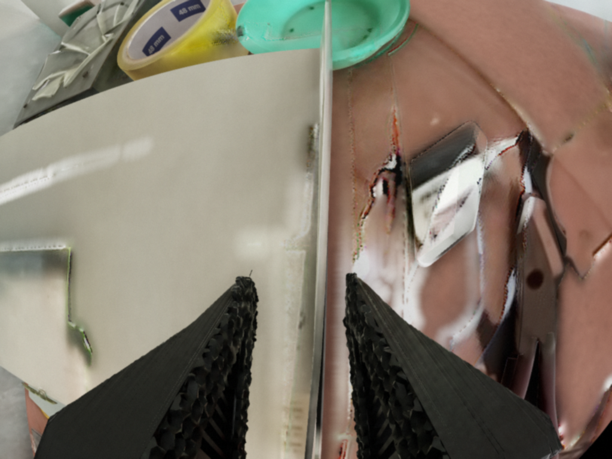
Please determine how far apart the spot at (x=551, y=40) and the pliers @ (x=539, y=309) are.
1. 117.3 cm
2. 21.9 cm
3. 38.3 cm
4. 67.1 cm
2.
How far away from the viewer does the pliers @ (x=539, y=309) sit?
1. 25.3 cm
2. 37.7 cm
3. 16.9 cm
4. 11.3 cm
4.
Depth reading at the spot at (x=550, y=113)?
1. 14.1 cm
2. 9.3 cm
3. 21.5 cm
1.
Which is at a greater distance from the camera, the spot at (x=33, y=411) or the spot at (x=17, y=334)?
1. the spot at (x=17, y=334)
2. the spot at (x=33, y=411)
2.
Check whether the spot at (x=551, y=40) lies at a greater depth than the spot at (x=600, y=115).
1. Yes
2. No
1.
